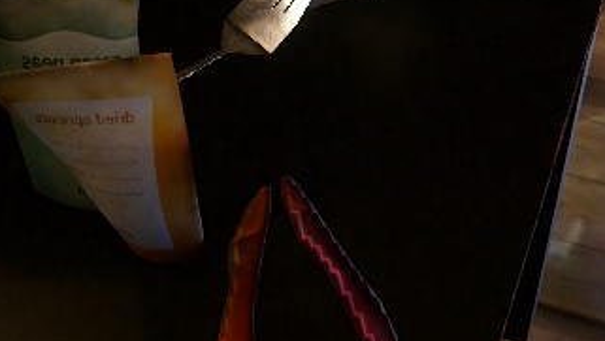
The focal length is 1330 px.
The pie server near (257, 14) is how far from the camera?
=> About 108.8 centimetres
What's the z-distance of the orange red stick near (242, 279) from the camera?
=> About 91.6 centimetres
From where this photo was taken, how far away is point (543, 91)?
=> About 104.6 centimetres
